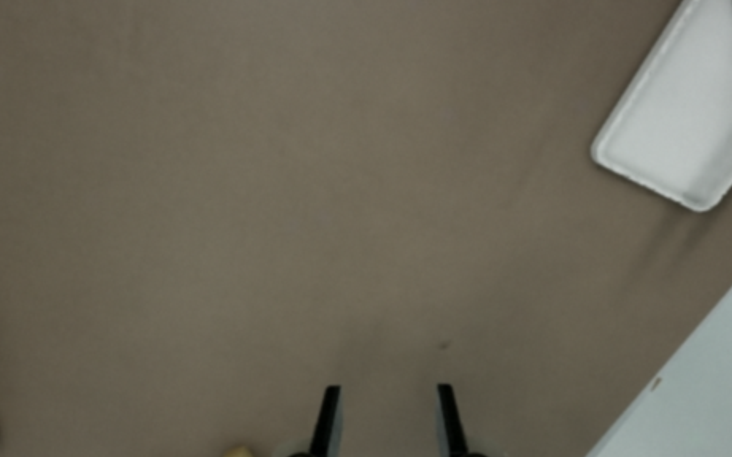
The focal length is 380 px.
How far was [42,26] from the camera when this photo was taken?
228 mm

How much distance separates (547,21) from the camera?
0.222 meters

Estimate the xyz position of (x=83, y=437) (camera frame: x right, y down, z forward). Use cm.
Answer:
(-24.6, 18.4, 35.5)

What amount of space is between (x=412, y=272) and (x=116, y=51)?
0.230 meters

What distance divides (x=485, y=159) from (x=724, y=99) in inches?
6.26

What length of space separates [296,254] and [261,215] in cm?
3.8

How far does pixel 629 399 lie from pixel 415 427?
204 millimetres

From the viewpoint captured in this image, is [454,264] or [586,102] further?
[454,264]

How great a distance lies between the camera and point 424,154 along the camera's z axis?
0.254 metres

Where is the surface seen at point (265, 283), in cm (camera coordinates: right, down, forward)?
(-7.3, 4.1, 29.3)

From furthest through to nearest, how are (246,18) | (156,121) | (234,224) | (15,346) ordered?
(15,346), (234,224), (156,121), (246,18)

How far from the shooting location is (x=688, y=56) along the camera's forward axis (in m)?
0.225

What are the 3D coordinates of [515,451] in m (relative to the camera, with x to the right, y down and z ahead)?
(0.150, 0.223, 0.370)

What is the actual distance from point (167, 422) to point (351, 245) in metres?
0.238

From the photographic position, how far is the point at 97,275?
0.952 feet

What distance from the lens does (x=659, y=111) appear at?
9.39 inches

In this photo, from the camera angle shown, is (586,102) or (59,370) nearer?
(586,102)

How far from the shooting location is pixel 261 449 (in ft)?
1.194

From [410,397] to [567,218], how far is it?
20.4 cm

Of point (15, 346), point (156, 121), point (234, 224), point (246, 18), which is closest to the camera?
point (246, 18)

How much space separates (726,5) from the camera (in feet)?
0.703

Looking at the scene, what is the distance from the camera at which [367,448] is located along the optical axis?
1.198 feet

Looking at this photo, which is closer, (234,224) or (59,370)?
(234,224)
